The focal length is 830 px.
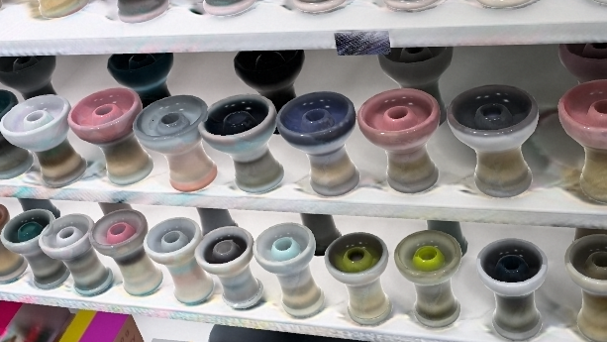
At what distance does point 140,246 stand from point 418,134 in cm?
33.6

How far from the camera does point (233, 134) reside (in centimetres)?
65.9

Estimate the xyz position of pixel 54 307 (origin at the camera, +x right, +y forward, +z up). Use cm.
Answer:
(-33.4, 110.5, -18.3)

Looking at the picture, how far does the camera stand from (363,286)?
0.730m

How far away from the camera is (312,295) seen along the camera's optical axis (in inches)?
30.70

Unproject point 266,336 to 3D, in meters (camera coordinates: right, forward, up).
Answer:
(-0.044, 0.984, -0.196)

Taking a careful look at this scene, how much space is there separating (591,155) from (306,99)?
219 mm

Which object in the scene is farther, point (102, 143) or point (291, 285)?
point (291, 285)

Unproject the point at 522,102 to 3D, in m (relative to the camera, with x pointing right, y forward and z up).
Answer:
(0.160, 0.608, 0.050)

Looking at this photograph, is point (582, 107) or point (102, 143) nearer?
point (582, 107)

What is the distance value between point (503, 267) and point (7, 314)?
2.123ft

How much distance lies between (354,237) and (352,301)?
6.0 centimetres

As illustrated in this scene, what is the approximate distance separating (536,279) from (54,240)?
473 mm

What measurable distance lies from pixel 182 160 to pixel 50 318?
0.514 m

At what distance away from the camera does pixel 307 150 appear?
0.629 meters

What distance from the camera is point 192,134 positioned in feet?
2.167

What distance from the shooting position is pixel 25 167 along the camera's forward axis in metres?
0.780

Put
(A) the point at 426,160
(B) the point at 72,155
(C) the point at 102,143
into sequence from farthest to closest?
1. (B) the point at 72,155
2. (C) the point at 102,143
3. (A) the point at 426,160

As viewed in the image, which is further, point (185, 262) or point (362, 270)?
point (185, 262)

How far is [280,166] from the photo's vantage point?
700 mm

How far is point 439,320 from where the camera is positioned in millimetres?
740

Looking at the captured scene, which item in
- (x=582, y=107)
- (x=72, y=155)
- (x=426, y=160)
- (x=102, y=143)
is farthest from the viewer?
(x=72, y=155)

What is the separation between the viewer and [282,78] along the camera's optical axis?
706 mm
